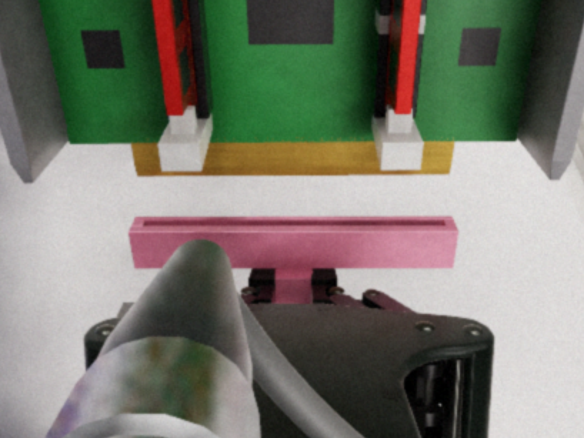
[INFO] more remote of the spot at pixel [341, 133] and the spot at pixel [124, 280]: the spot at pixel [124, 280]
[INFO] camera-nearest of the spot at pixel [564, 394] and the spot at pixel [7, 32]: the spot at pixel [7, 32]
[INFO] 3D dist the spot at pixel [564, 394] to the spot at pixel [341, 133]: 18 centimetres
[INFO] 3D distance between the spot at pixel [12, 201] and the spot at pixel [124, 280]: 7 centimetres
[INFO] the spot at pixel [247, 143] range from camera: 17 centimetres
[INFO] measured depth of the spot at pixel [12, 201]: 28 centimetres
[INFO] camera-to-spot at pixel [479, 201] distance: 28 centimetres
